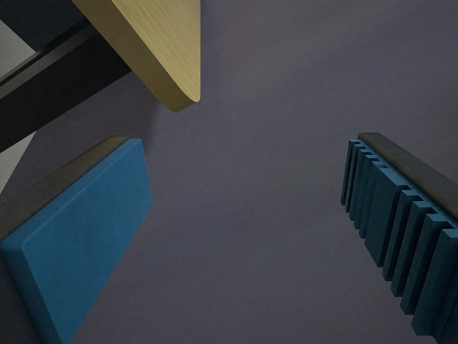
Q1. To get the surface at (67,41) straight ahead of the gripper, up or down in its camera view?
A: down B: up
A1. B: up

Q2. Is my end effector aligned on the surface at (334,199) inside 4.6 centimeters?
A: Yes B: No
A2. B: No

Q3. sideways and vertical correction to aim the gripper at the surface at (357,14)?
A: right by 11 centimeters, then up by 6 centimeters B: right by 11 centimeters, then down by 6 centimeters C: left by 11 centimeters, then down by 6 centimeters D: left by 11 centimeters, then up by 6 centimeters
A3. A: right by 11 centimeters, then up by 6 centimeters

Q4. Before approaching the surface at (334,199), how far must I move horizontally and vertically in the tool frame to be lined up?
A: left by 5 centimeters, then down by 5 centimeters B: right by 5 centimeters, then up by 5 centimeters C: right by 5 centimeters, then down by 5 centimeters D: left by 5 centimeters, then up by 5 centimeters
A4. C: right by 5 centimeters, then down by 5 centimeters

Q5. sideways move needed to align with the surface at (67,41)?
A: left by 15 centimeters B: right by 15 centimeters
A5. A: left by 15 centimeters

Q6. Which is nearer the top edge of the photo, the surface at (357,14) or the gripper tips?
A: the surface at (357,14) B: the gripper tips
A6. A: the surface at (357,14)

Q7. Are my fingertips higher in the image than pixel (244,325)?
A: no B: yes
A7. B: yes

